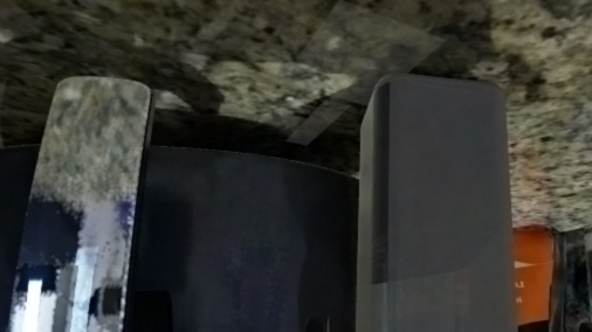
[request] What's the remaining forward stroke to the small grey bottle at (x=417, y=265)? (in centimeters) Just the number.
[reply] 1
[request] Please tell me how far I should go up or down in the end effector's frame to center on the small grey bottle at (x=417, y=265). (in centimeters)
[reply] up by 2
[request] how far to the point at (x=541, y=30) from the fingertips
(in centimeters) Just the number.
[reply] 11
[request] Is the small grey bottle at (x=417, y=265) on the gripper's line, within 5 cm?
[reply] Yes
